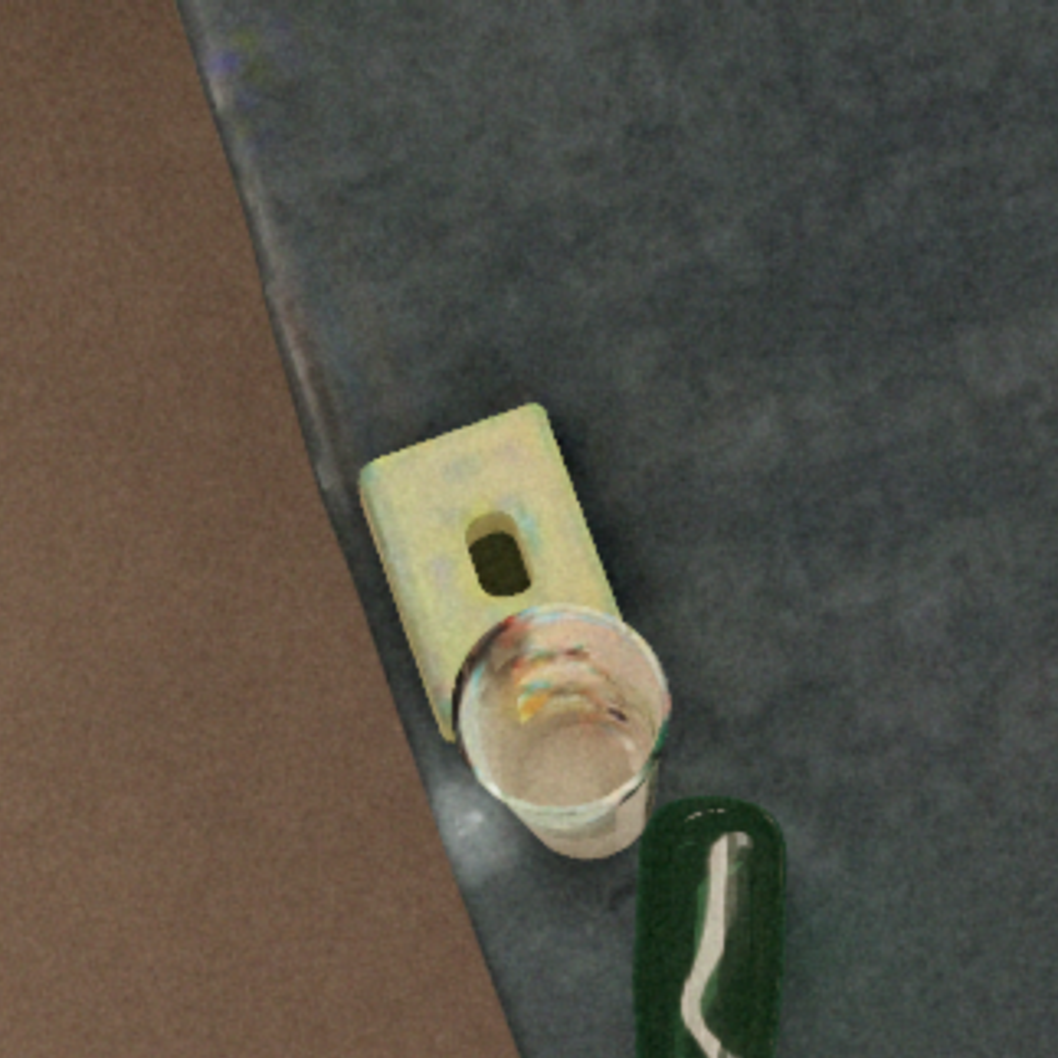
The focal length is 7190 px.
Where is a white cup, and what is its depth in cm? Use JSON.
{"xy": [581, 768], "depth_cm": 284.0}
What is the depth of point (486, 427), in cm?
286.4
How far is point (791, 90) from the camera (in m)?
2.941
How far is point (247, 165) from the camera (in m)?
2.940
